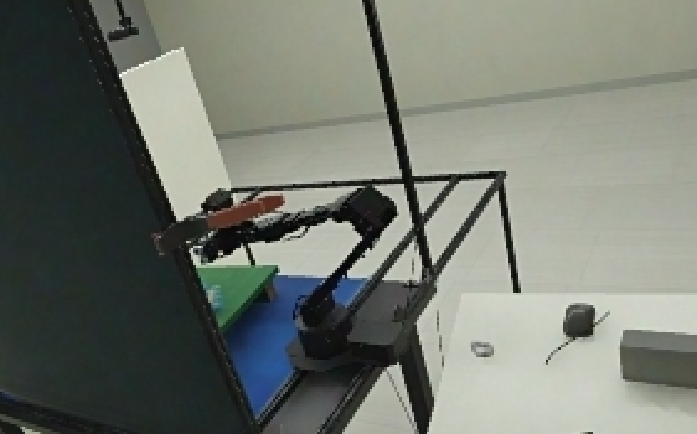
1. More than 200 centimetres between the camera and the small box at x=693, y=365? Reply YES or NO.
NO
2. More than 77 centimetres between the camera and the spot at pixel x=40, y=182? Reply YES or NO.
YES
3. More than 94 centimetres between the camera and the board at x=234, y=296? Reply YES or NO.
YES
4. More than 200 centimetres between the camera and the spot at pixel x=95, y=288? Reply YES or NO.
NO
